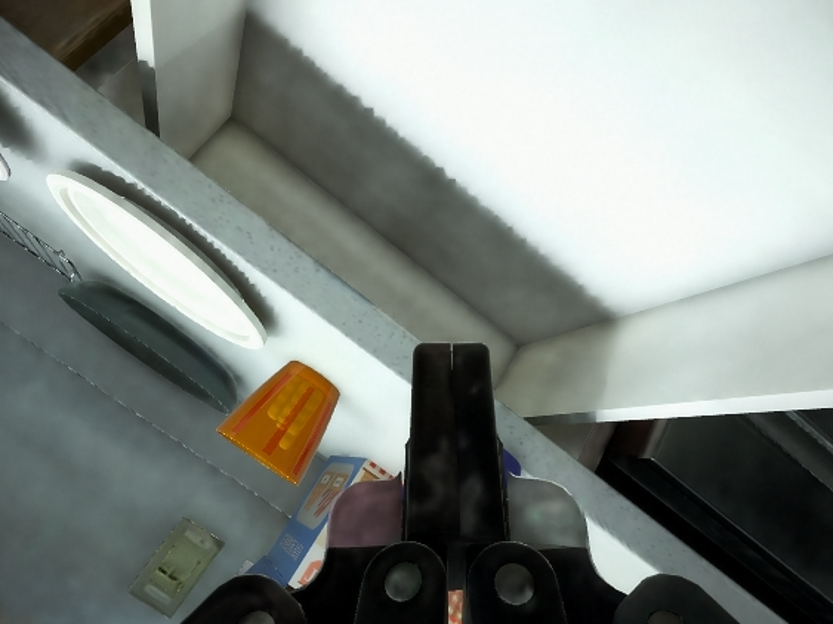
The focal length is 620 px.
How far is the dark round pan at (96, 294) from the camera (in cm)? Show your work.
True size ~ 23.1 cm
Opposite edges: (71, 282), (238, 401)
Size in pixels = sqrt((238 - 71)**2 + (401 - 282)**2) = 205 px
Depth = focal length * true size / size in pixels = 620 * 23.1 / 205 = 69.9 cm
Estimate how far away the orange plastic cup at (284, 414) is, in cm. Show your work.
True size ~ 6.5 cm
Opposite edges: (253, 393), (321, 439)
Size in pixels = sqrt((321 - 253)**2 + (439 - 393)**2) = 82 px
Depth = focal length * true size / size in pixels = 620 * 6.5 / 82 = 49.1 cm
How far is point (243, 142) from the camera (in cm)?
59.0
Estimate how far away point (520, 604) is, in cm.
7.8
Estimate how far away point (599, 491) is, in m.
0.431
